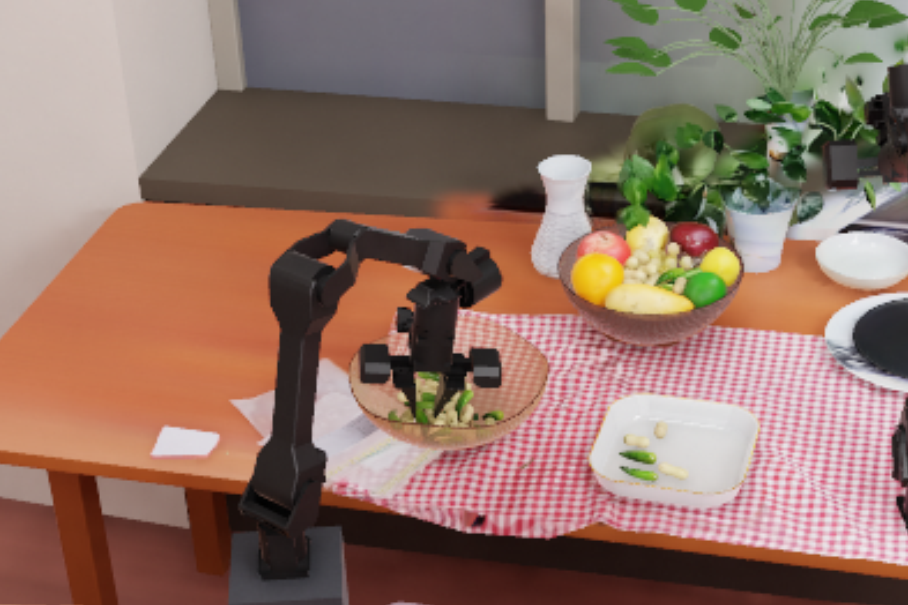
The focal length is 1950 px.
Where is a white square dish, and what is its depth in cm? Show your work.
Position in the image: (719, 467)
Edge pixels: (596, 439), (750, 461)
Size in pixels = sqrt((750 - 596)**2 + (461 - 439)**2) = 156 px
Actual size ~ 20.1 cm
Depth = focal length * actual size / size in pixels = 1950 * 20.1 / 156 = 251.2 cm
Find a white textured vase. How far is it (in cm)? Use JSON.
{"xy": [557, 183], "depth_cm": 289.0}
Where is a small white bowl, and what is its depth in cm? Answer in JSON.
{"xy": [881, 255], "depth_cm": 295.0}
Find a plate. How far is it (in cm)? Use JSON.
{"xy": [837, 347], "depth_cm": 272.9}
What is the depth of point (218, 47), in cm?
352.4
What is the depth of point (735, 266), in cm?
273.4
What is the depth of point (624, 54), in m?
2.912
